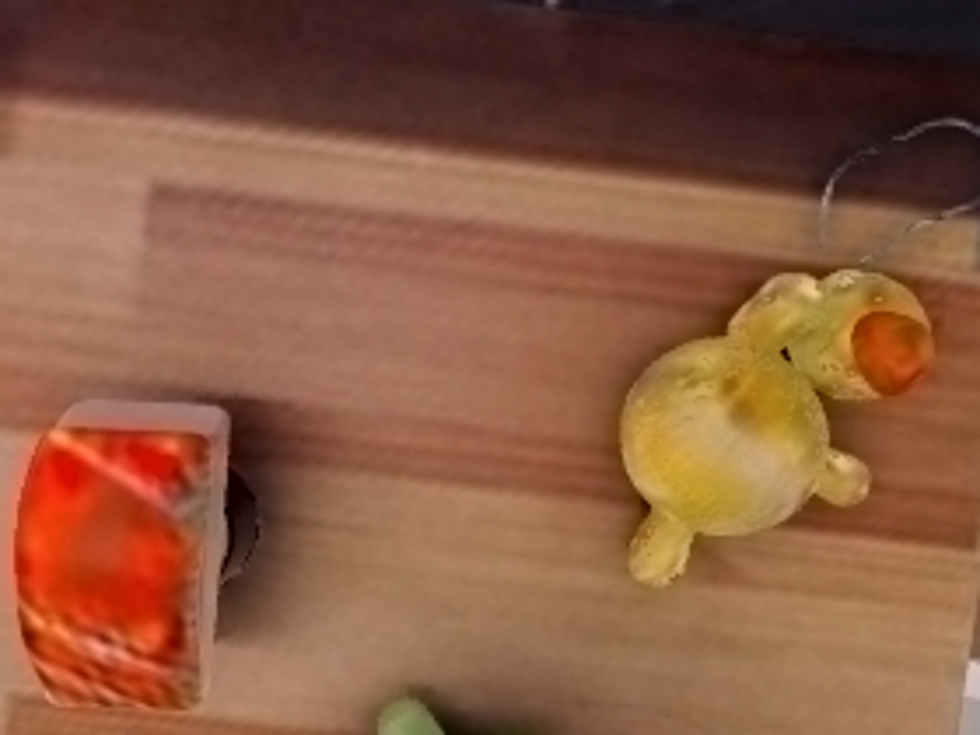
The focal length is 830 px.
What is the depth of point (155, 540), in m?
0.14
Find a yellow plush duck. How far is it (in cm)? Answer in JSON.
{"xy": [736, 411], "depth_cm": 15.3}
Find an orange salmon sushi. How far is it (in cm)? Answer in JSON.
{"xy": [127, 477], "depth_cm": 14.1}
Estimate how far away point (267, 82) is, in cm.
18.8
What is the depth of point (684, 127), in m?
0.19
